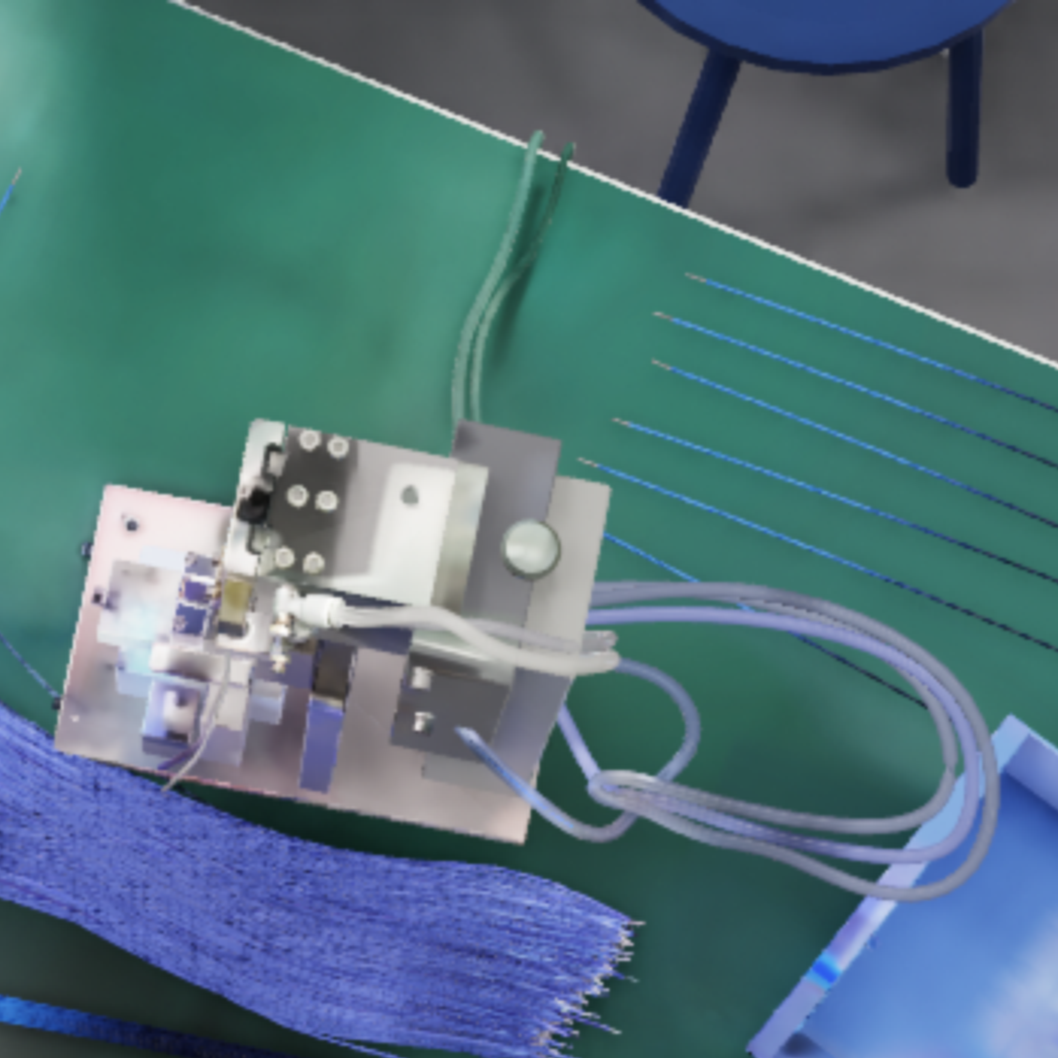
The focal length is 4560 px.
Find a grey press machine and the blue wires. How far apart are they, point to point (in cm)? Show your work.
Grey press machine: pixel (416, 532), depth: about 173.0 cm
Blue wires: pixel (183, 829), depth: about 199.9 cm
Difference across the image: about 15.8 cm
Depth difference = 199.9 - 173.0 = 26.9 cm
Total distance = sqrt(difference across the image^2 + depth difference^2) = sqrt(15.8^2 + 26.9^2) = 31.2 cm
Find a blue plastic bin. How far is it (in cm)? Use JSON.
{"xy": [1038, 980], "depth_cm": 202.4}
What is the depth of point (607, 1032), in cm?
201.2
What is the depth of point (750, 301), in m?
2.08
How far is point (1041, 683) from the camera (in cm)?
205.3
